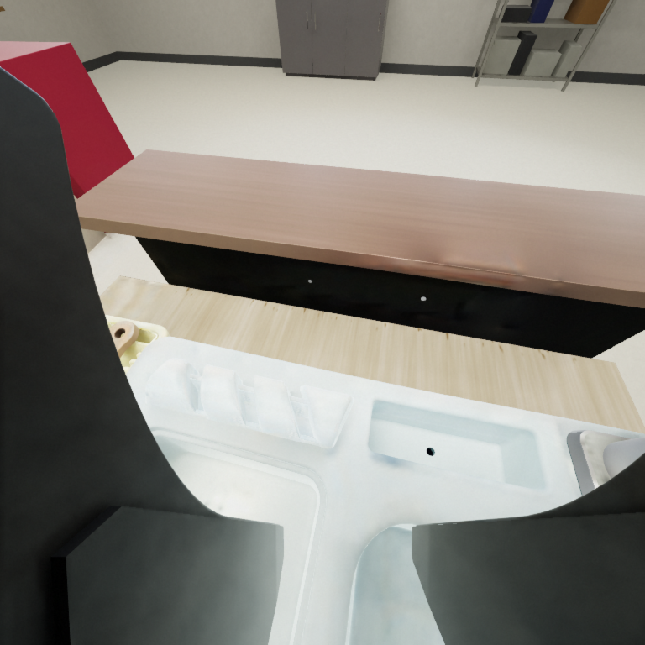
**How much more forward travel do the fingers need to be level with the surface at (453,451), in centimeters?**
8.9 cm

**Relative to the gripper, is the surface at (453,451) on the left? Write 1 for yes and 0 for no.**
0

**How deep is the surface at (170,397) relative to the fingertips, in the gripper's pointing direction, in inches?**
2.5 in

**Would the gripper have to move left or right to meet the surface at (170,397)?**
left

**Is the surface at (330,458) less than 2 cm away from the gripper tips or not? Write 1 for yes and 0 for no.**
0

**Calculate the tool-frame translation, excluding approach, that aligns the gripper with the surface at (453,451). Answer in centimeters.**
right: 8.2 cm / down: 1.9 cm

